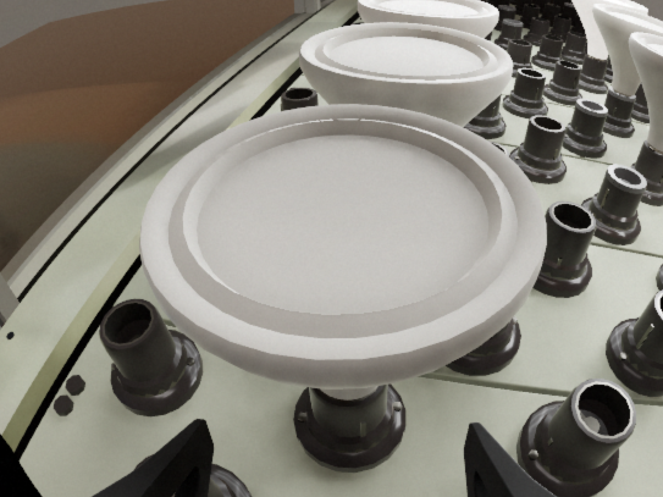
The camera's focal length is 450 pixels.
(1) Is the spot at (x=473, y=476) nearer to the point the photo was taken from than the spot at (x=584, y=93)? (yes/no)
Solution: Yes
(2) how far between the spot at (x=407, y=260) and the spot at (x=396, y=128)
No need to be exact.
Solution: 7 centimetres
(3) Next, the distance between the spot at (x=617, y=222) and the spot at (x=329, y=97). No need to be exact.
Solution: 26 centimetres
